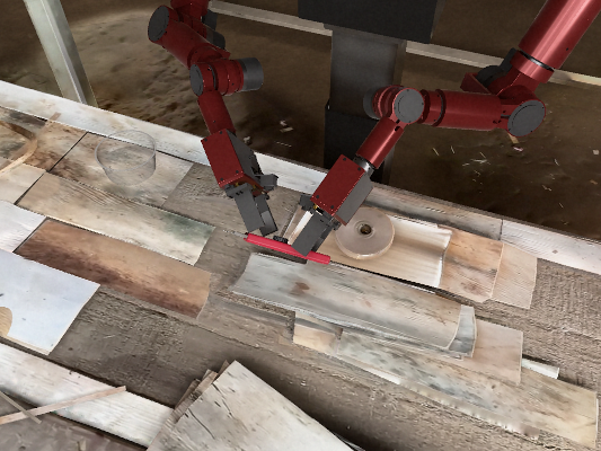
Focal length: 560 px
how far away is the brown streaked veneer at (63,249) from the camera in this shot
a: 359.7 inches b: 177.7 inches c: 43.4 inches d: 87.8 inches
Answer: c
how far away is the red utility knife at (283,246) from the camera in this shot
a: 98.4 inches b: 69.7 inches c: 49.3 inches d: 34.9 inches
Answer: d
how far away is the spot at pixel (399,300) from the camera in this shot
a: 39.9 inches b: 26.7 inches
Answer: a
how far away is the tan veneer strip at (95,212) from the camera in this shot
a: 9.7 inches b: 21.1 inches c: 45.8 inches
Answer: c
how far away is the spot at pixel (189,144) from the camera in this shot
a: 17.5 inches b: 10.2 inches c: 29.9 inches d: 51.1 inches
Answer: d
